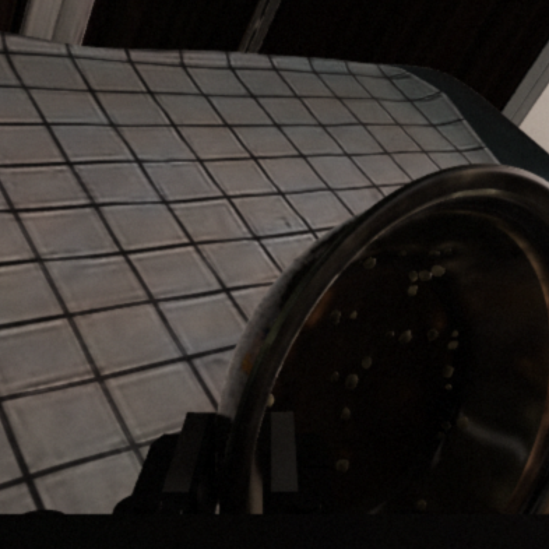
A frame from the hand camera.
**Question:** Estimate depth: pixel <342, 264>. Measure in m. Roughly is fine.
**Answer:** 0.16 meters

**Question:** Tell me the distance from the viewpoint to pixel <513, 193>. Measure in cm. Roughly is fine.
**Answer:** 19 centimeters

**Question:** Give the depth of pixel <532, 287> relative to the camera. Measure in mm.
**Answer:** 222 millimeters

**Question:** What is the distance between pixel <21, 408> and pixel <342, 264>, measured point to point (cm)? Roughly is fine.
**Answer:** 22 centimeters

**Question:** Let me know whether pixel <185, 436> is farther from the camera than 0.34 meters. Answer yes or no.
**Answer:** no

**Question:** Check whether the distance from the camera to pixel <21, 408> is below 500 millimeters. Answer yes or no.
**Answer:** yes

